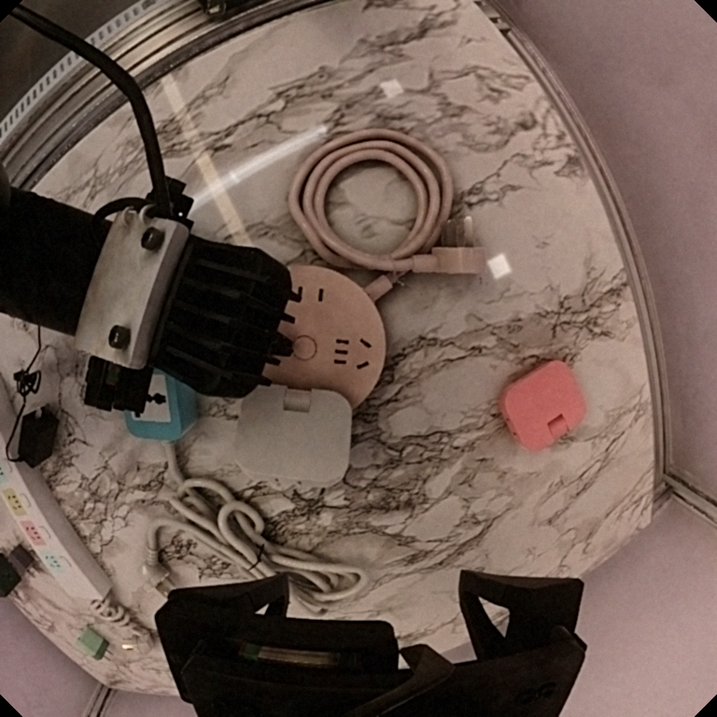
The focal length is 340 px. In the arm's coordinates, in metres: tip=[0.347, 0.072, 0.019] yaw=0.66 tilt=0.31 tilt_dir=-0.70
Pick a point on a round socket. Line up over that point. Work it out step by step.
Round socket: at (323, 326)
Going straight down, the gripper lands at: (358, 478)
Offset right in the picture ~ -0.024 m
Offset up in the picture ~ 0.122 m
Picture right, in the arm's axes = (cos(yaw), sin(yaw)) = (cos(0.66), sin(0.66)) = (0.790, 0.613)
Picture up, in the arm's axes = (-sin(yaw), cos(yaw)) = (-0.613, 0.790)
Move = offset right * picture right + offset up * picture up = -0.024 * (0.790, 0.613) + 0.122 * (-0.613, 0.790) = (-0.094, 0.082) m
Target = tip + move = (0.347, 0.072) + (-0.094, 0.082) = (0.253, 0.154) m
Distance to move = sqrt((-0.094)**2 + 0.082**2) = 0.125 m
Lined up before moving (within 0.02 m)? 0.125 >= 0.02, so no
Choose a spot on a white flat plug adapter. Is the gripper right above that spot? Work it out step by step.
White flat plug adapter: at (269, 442)
Going straight down, the gripper lands at: (358, 478)
Offset right in the picture ~ -0.054 m
Offset up in the picture ~ 0.062 m
Picture right, in the arm's axes = (cos(yaw), sin(yaw)) = (cos(0.66), sin(0.66)) = (0.790, 0.613)
Picture up, in the arm's axes = (-sin(yaw), cos(yaw)) = (-0.613, 0.790)
Move = offset right * picture right + offset up * picture up = -0.054 * (0.790, 0.613) + 0.062 * (-0.613, 0.790) = (-0.081, 0.016) m
Target = tip + move = (0.347, 0.072) + (-0.081, 0.016) = (0.266, 0.088) m
Distance to move = sqrt((-0.081)**2 + 0.016**2) = 0.083 m
Lined up (within 0.02 m)? 0.083 >= 0.02, so no
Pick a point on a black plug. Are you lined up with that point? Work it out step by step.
Black plug: at (34, 449)
Going straight down, the gripper lands at: (358, 478)
Offset right in the picture ~ -0.298 m
Offset up in the picture ~ 0.022 m
Picture right, in the arm's axes = (cos(yaw), sin(yaw)) = (cos(0.66), sin(0.66)) = (0.790, 0.613)
Picture up, in the arm's axes = (-sin(yaw), cos(yaw)) = (-0.613, 0.790)
Move = offset right * picture right + offset up * picture up = -0.298 * (0.790, 0.613) + 0.022 * (-0.613, 0.790) = (-0.249, -0.165) m
Target = tip + move = (0.347, 0.072) + (-0.249, -0.165) = (0.098, -0.093) m
Distance to move = sqrt((-0.249)**2 + (-0.165)**2) = 0.299 m
Lined up (within 0.02 m)? 0.299 >= 0.02, so no
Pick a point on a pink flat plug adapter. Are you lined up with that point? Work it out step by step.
Pink flat plug adapter: at (554, 397)
Going straight down, the gripper lands at: (358, 478)
Offset right in the picture ~ 0.149 m
Offset up in the picture ~ 0.069 m
Picture right, in the arm's axes = (cos(yaw), sin(yaw)) = (cos(0.66), sin(0.66)) = (0.790, 0.613)
Picture up, in the arm's axes = (-sin(yaw), cos(yaw)) = (-0.613, 0.790)
Move = offset right * picture right + offset up * picture up = 0.149 * (0.790, 0.613) + 0.069 * (-0.613, 0.790) = (0.075, 0.146) m
Target = tip + move = (0.347, 0.072) + (0.075, 0.146) = (0.422, 0.218) m
Distance to move = sqrt(0.075**2 + 0.146**2) = 0.164 m
Lined up (within 0.02 m)? 0.164 >= 0.02, so no
